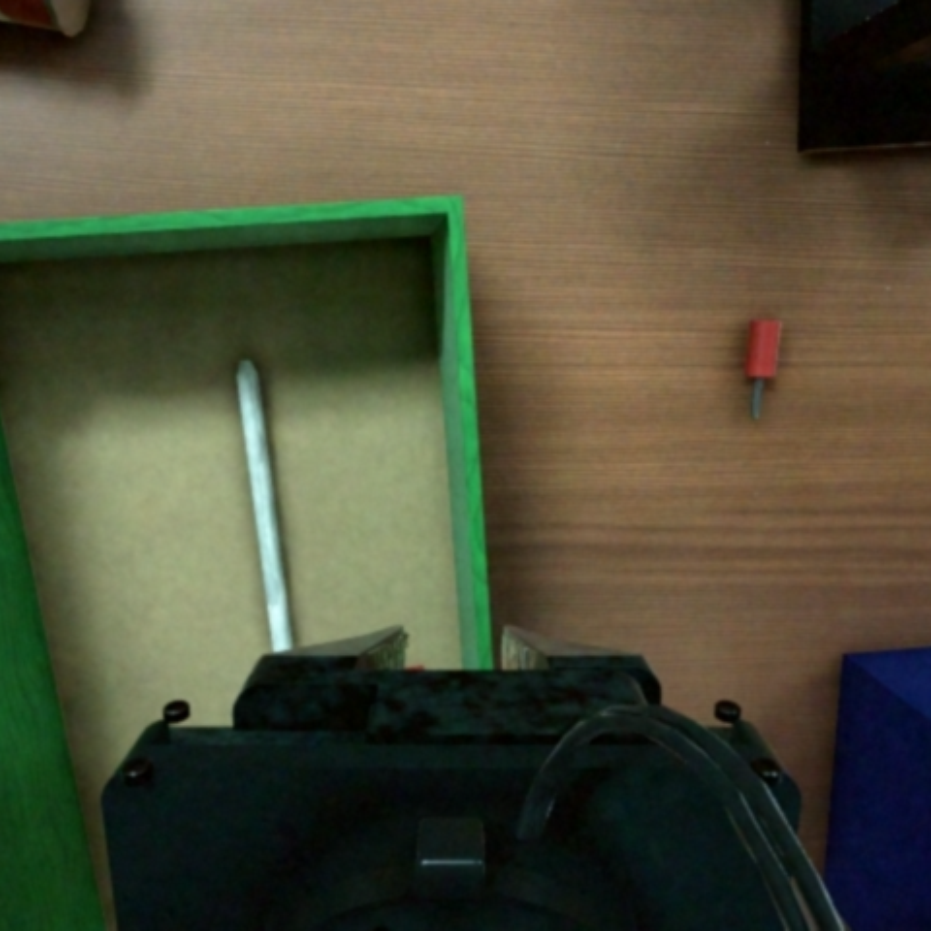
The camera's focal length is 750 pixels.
gripper to the pin at (759,353) move?? left right up down fwd back
[A] 0.133 metres left, 0.071 metres down and 0.134 metres forward
[B] 0.133 metres right, 0.071 metres up and 0.134 metres forward
[C] 0.133 metres left, 0.071 metres up and 0.134 metres forward
[D] 0.133 metres right, 0.071 metres down and 0.134 metres forward
-> B
How far must the arm move sideways so the gripper is aligned with pixel (584,136)?
[A] 0.054 metres left
[B] 0.054 metres right
-> B
How far is the fingertip position from pixel (165,615)?
[A] 0.380 metres
[B] 0.257 metres
[C] 0.174 metres
-> C
Measured only along the gripper's pointing direction, how far away from the fingertips is pixel (584,136)?
[A] 0.139 metres
[B] 0.266 metres
[C] 0.073 metres
-> A
up or down, gripper frame, gripper line to pixel (584,136), how far
[A] 0.159 metres up
[B] 0.159 metres down
-> A
